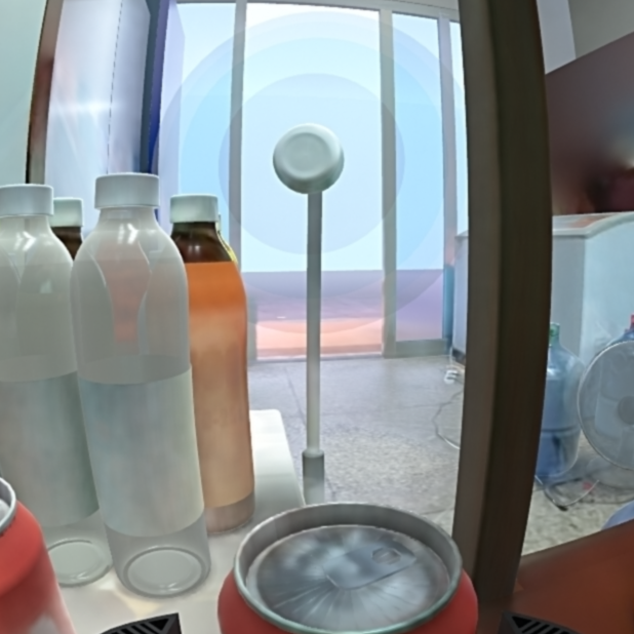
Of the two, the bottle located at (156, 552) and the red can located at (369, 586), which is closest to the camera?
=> red can
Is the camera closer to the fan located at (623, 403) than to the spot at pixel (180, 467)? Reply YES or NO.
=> NO.
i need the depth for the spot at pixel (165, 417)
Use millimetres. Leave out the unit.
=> 215
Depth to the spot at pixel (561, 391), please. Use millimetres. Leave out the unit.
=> 1302
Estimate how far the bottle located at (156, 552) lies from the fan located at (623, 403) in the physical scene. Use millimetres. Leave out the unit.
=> 1352
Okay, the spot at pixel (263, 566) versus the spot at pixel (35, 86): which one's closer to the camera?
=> spot at pixel (263, 566)
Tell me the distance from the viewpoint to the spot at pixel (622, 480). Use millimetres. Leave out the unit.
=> 1215
